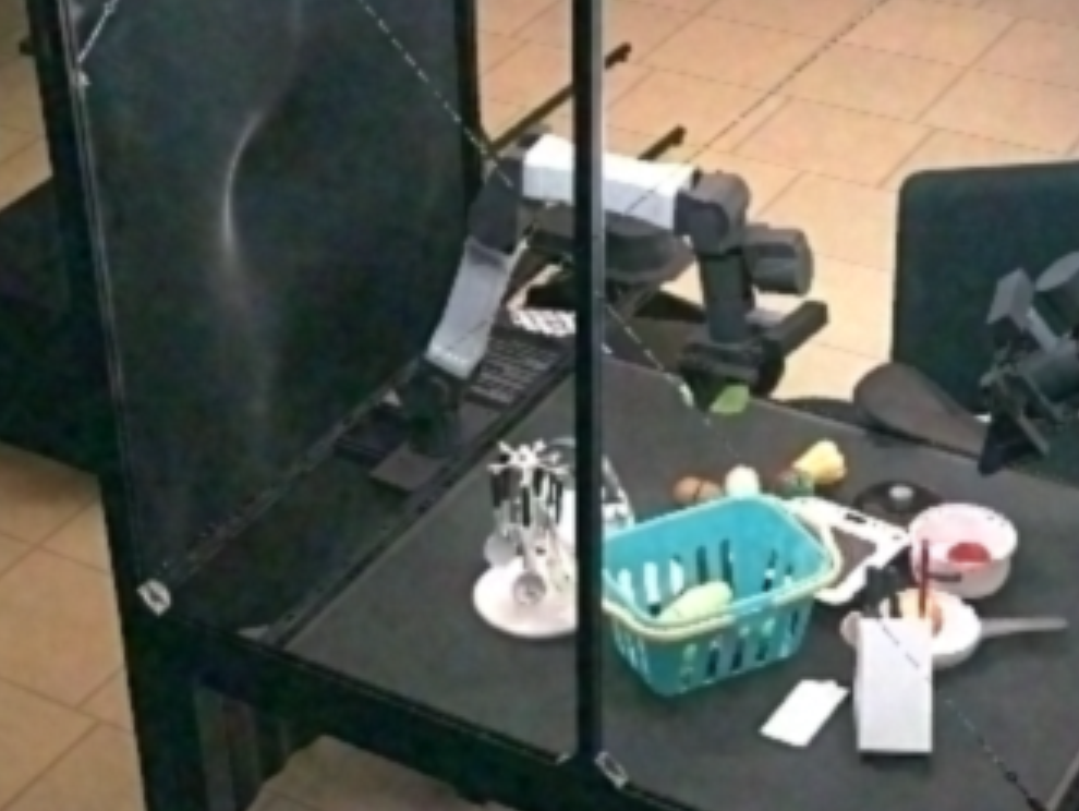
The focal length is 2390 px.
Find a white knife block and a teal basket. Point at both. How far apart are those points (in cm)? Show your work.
White knife block: pixel (894, 727), depth ~ 246.1 cm
Teal basket: pixel (760, 531), depth ~ 266.8 cm
Difference in the image plane ~ 22.4 cm
Depth difference = 266.8 - 246.1 = 20.7 cm
Total distance = sqrt(difference in the image plane**2 + depth difference**2) = sqrt(22.4**2 + 20.7**2) = 30.5 cm
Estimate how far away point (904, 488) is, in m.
2.816
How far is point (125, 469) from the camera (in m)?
2.650
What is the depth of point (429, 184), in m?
3.073
